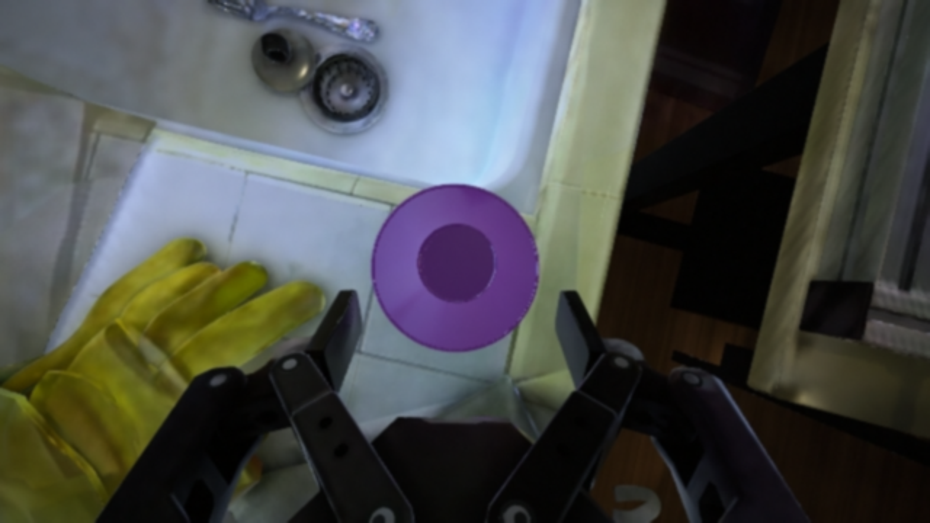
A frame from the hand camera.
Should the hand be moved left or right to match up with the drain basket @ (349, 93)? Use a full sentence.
Relative to the end effector, the drain basket @ (349, 93) falls on the left.
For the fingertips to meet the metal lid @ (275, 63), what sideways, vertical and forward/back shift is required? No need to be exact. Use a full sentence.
I can touch the metal lid @ (275, 63) with my fingertips by moving 9 inches to the left, 4 inches up and 14 inches forward.
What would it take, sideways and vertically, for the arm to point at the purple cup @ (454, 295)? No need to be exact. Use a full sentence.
Before approaching the purple cup @ (454, 295), the arm must first move 0 inches to the left and 2 inches down.
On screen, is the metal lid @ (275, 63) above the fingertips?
Yes.
